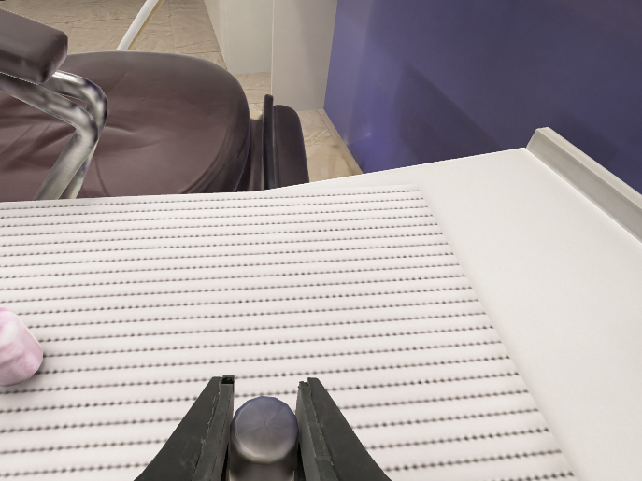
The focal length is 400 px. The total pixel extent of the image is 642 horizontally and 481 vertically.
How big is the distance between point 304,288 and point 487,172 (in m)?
0.207

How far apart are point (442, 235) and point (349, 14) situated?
1420 millimetres

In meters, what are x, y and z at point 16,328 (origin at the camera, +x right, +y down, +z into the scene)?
(-0.143, 0.041, 0.173)

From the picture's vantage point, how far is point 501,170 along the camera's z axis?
1.199ft

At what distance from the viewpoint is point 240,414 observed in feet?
0.265

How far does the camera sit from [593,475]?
0.204m

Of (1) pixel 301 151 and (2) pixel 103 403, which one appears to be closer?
(2) pixel 103 403

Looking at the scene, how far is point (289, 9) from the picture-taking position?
150.1 centimetres

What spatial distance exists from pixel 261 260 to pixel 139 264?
78mm

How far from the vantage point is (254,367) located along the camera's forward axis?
8.29 inches

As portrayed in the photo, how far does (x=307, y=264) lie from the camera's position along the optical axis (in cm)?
26.3

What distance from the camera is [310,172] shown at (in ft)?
5.050

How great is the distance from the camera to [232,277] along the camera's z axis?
249 mm

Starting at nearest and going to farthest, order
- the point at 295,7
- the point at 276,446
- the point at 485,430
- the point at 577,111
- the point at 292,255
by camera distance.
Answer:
the point at 276,446, the point at 485,430, the point at 292,255, the point at 577,111, the point at 295,7

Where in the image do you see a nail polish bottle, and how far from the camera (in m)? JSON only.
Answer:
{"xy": [14, 361], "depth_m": 0.175}

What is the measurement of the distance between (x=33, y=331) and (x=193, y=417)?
0.192m

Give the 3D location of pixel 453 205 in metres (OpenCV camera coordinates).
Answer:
(0.101, -0.027, 0.326)

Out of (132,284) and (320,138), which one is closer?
(132,284)
